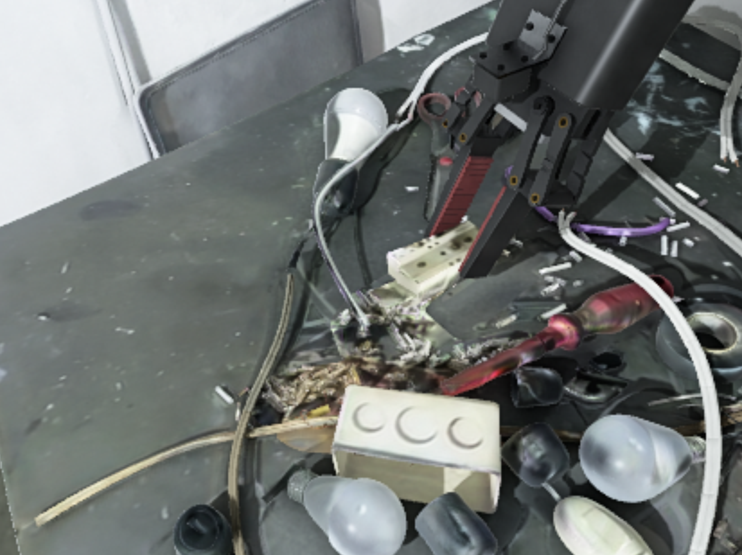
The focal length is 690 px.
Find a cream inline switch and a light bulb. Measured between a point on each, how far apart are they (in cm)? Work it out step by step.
Cream inline switch: pixel (599, 528), depth ≈ 40.1 cm
Light bulb: pixel (618, 469), depth ≈ 41.1 cm
Difference across the image ≈ 3.6 cm
Depth difference = 41.1 − 40.1 = 1.0 cm
Distance = √(difference across the image² + depth difference²) = √(3.6² + 1.0²) = 3.7 cm
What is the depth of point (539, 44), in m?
0.389
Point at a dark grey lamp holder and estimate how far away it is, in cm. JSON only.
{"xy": [451, 523], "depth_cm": 41.2}
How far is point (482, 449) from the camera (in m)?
0.416
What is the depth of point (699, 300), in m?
0.504
